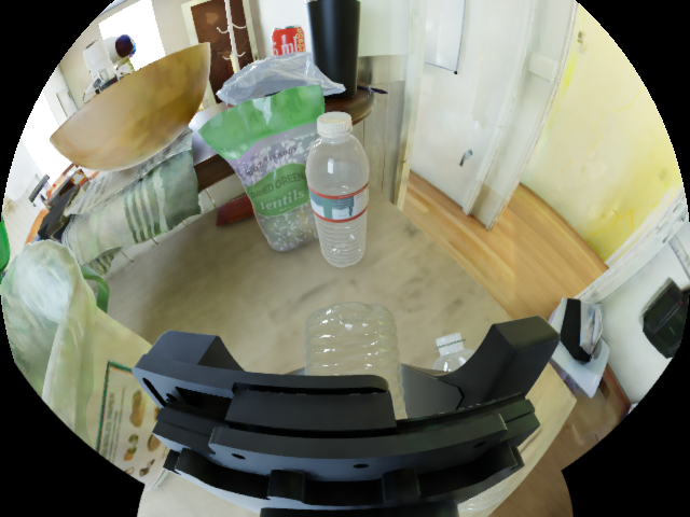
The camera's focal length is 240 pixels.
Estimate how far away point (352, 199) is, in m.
0.22
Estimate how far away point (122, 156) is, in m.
0.18
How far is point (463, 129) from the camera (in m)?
1.24
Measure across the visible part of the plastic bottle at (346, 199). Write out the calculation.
Actual size ≈ 5.7 cm
Opposite edges: (311, 203), (368, 198)
Size in the image = √((368 − 311)² + (203 − 198)²) = 57 px
